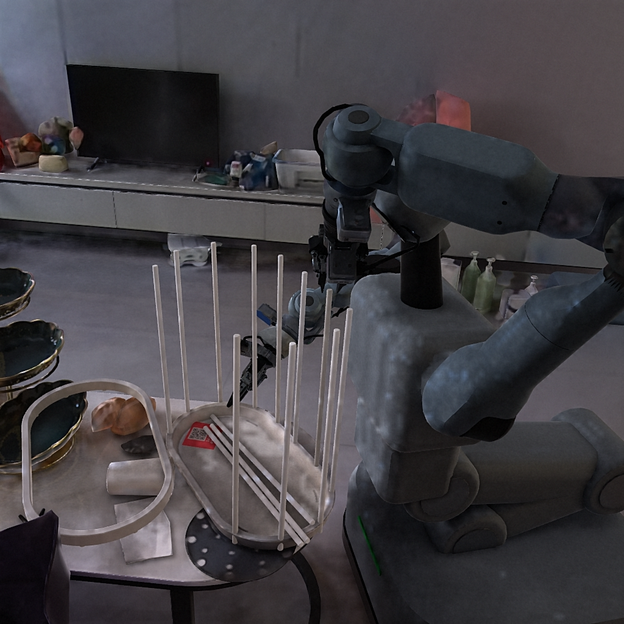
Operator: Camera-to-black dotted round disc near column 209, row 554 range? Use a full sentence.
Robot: In camera coordinates, the black dotted round disc near column 209, row 554 has a depth of 41.3 in.
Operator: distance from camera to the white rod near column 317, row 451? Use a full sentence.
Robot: The range from the camera to the white rod near column 317, row 451 is 47.3 in.
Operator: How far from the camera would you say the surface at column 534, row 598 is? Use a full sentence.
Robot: The photo places the surface at column 534, row 598 at a depth of 45.7 in.
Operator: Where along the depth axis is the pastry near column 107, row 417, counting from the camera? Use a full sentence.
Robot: The z-distance from the camera to the pastry near column 107, row 417 is 50.5 in.
